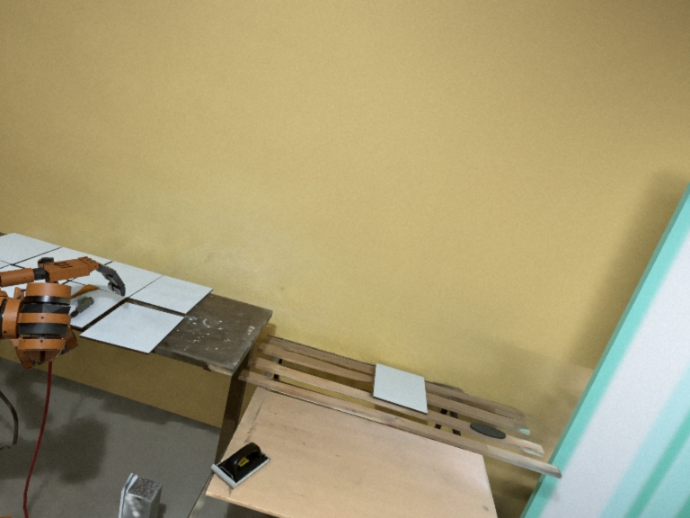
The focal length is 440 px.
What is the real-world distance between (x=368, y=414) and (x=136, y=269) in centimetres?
130.3

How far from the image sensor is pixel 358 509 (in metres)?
1.451

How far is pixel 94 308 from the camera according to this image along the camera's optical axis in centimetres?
172.9

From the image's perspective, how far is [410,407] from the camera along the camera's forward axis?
6.674ft

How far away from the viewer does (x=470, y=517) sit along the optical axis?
1537 mm

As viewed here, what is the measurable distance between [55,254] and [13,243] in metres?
0.208

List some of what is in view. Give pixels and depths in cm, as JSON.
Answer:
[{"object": "white panel", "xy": [122, 329], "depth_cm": 164.0}]

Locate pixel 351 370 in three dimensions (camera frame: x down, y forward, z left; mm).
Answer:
(568, 2221, -34)

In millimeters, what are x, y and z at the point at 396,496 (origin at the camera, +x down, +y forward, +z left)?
(836, 1540, -182)

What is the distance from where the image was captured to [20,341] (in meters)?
1.019

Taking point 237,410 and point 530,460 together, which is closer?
point 530,460

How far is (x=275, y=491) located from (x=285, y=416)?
14.37 inches

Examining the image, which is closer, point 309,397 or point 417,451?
point 417,451

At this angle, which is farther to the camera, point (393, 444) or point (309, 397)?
point (309, 397)

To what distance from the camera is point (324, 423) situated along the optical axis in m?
1.803

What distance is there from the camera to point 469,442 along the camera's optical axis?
193.1 cm

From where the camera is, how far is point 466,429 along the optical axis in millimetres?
2012

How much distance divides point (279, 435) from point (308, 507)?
12.61 inches
